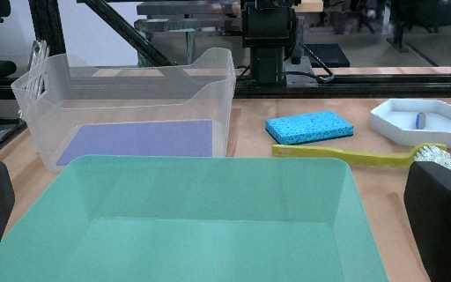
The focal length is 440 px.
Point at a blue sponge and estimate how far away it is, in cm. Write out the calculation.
Position in the image: (300, 131)
Edges: (269, 134), (348, 122)
Size in the image = √((348 − 269)² + (134 − 122)²) = 80 px
True size ≈ 10.8 cm
Distance from the camera = focal length × true size / size in the image = 440 × 10.8 / 80 = 59.4 cm
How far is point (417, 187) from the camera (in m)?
0.086
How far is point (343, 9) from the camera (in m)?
0.542
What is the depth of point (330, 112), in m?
0.634
